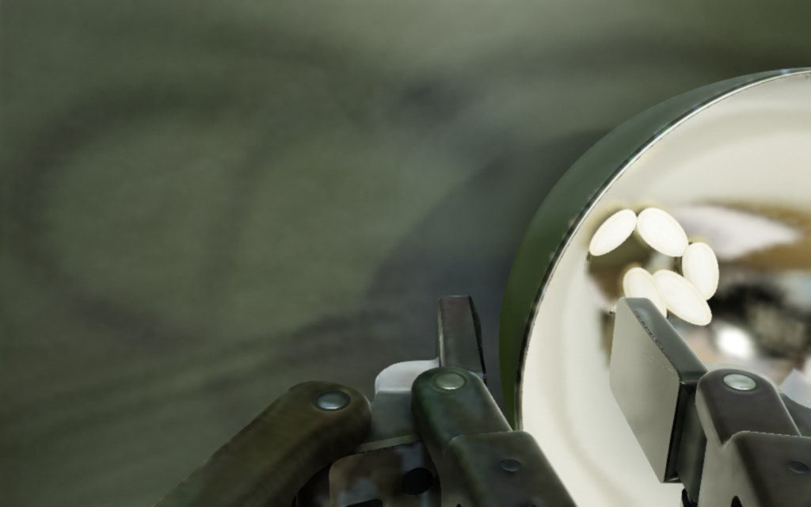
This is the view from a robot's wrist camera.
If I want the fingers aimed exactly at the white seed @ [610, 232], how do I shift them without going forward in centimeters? Right: 2.9 cm, up: 0.7 cm
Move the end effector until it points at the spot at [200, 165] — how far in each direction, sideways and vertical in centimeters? Left: 7.7 cm, up: 3.2 cm
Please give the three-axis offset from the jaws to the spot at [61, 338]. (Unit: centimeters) Left: 11.1 cm, down: 0.9 cm, forward: 2.0 cm
